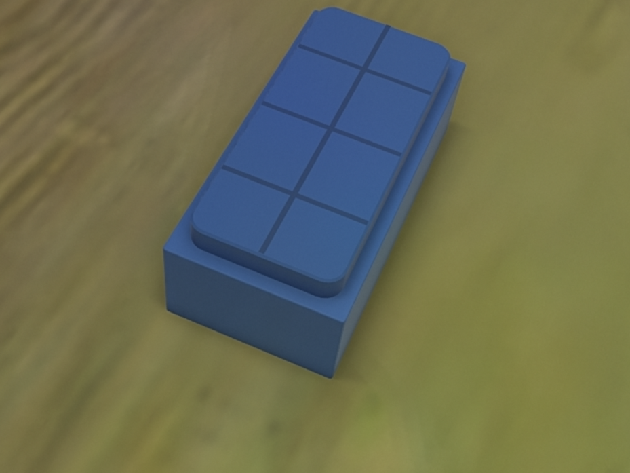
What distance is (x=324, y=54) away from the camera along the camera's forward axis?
182mm

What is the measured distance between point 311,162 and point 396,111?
0.78 inches

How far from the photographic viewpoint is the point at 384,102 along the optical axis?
0.177m

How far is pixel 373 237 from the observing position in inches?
6.52

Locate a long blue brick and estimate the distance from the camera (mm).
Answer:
(274, 216), 160 mm

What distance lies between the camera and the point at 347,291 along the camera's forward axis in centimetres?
15.9

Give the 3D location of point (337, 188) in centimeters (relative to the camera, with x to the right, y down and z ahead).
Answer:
(0.4, -0.8, 16.5)

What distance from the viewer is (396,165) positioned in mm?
169

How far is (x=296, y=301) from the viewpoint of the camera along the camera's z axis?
157 millimetres

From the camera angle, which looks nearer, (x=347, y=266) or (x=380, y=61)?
(x=347, y=266)

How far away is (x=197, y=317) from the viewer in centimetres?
17.3

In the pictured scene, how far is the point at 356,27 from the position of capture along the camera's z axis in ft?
0.614

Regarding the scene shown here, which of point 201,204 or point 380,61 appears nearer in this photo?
point 201,204

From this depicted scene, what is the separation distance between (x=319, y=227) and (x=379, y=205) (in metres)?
0.011

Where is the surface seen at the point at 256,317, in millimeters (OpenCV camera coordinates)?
(-10, 13, 165)

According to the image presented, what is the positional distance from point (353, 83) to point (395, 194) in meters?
0.023
